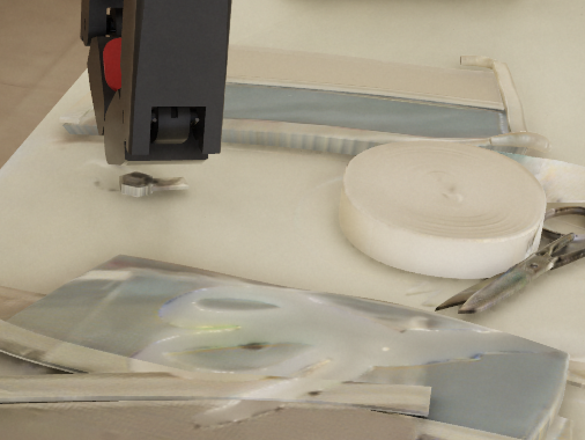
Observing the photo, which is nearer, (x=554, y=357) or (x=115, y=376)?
(x=115, y=376)

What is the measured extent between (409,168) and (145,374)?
0.769 ft

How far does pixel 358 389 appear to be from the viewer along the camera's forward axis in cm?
72.1

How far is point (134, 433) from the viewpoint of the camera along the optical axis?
2.232 feet

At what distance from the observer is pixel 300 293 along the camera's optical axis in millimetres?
802

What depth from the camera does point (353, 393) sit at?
2.357 feet

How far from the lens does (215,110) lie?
80.6cm

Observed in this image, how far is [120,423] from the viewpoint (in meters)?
0.69

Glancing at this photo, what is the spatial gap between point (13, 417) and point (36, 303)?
9.3 centimetres

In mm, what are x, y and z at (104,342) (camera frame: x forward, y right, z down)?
(744, -75, 49)

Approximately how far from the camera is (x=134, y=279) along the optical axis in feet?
2.61

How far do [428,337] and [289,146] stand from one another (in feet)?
0.70

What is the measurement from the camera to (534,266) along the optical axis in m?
0.85

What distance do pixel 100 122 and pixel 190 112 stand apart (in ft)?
0.28

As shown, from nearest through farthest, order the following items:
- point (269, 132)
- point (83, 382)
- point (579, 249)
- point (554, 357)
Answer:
point (83, 382), point (554, 357), point (579, 249), point (269, 132)

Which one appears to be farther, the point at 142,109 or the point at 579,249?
the point at 579,249

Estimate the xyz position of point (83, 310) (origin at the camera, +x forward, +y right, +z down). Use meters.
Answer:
(0.765, -0.086, 0.037)
